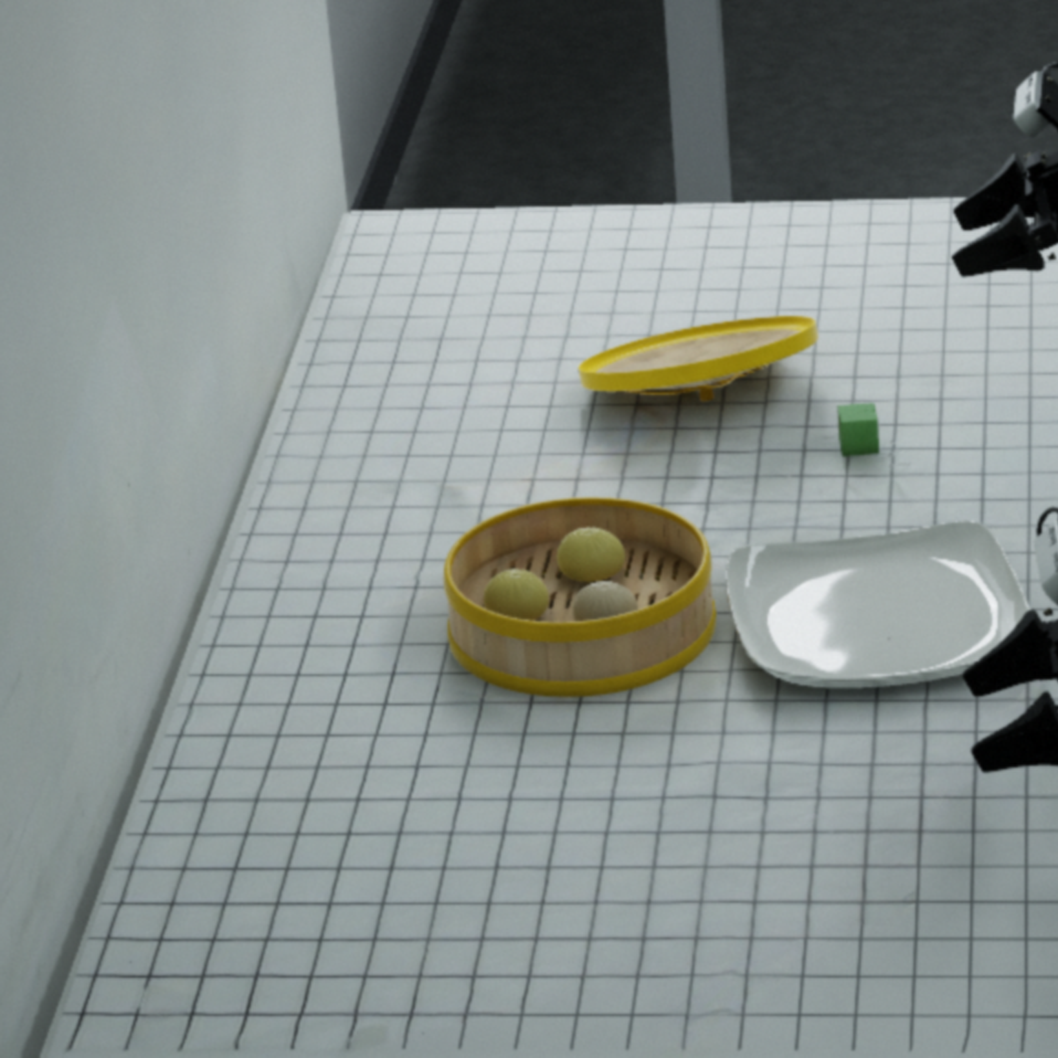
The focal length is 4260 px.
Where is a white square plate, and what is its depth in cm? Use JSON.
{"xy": [876, 633], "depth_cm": 345.4}
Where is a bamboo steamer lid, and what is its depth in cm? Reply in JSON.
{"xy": [702, 344], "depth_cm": 393.3}
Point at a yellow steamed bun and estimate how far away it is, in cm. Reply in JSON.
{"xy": [596, 558], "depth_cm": 349.9}
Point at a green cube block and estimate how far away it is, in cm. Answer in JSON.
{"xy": [856, 423], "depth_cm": 372.5}
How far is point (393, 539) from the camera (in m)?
3.662
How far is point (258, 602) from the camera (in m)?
3.580
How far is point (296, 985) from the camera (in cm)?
307.5
